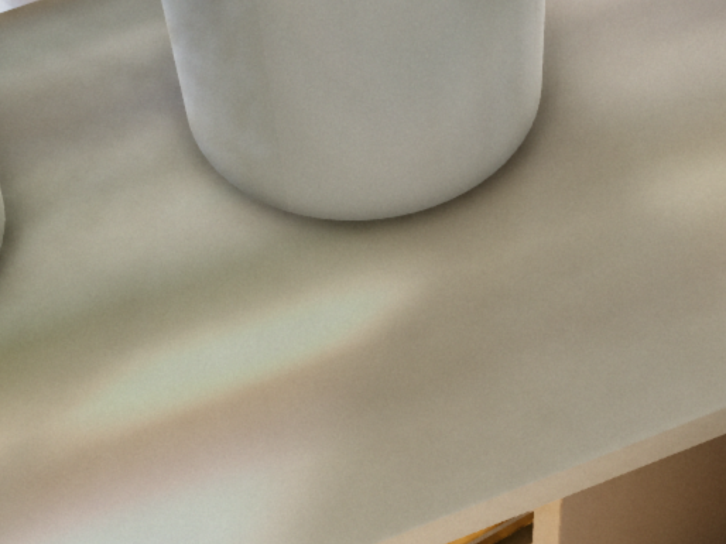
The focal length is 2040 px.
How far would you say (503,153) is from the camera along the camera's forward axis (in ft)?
2.25

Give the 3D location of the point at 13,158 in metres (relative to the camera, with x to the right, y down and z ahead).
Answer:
(-0.121, -0.039, 0.706)

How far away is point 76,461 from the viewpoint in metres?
0.63

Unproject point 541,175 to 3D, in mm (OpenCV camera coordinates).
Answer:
(60, -32, 690)

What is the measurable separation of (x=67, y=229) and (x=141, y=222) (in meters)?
0.03

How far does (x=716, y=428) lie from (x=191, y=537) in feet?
0.55

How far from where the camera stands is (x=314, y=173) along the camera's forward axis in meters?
0.66

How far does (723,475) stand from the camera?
0.69 meters

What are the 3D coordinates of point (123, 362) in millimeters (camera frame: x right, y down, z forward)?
(-77, 29, 650)

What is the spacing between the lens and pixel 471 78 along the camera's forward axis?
64.3 centimetres

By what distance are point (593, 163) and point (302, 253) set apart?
104mm

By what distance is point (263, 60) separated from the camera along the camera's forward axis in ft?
2.05

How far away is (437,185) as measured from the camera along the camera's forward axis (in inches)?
26.54

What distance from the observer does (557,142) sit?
69.9 centimetres

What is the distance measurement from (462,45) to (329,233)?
8.6cm

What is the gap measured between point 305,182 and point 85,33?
125 mm

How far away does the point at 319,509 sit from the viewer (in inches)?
24.15

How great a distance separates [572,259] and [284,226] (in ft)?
0.32
